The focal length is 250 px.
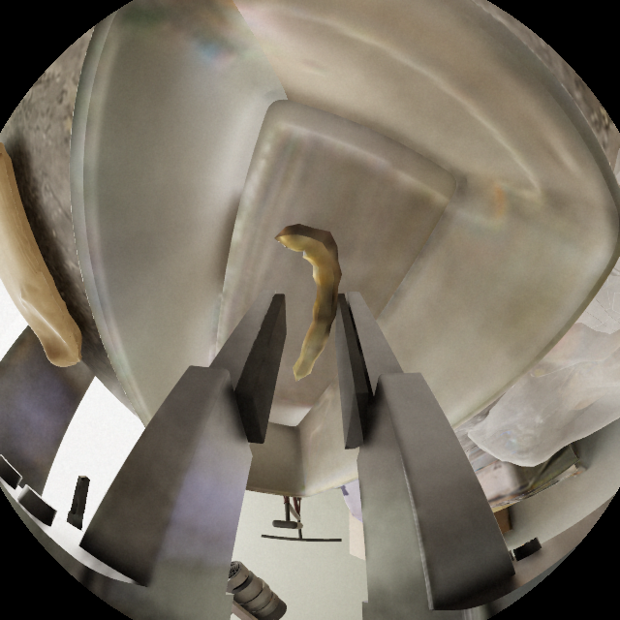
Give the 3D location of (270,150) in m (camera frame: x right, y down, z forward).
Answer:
(-0.016, -0.065, 0.086)

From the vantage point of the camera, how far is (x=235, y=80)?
0.05 m

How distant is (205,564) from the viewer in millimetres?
16

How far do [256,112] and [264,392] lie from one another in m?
0.10

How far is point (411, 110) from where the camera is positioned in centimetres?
5.3

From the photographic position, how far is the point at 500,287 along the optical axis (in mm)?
70

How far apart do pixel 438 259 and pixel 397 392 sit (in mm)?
95

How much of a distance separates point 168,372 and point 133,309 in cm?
5.3

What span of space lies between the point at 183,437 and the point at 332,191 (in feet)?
0.33

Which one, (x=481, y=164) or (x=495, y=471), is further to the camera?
(x=495, y=471)

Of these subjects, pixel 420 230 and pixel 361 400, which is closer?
pixel 361 400

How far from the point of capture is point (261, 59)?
0.04 meters

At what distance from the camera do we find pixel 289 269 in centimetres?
12.2

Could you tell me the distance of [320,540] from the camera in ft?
3.63

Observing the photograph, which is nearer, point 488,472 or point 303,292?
point 303,292

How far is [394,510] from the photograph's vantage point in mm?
19

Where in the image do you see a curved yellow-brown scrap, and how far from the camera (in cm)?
(319, 330), 7.5 cm

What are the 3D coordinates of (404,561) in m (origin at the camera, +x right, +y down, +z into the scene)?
(0.009, 0.024, 0.013)
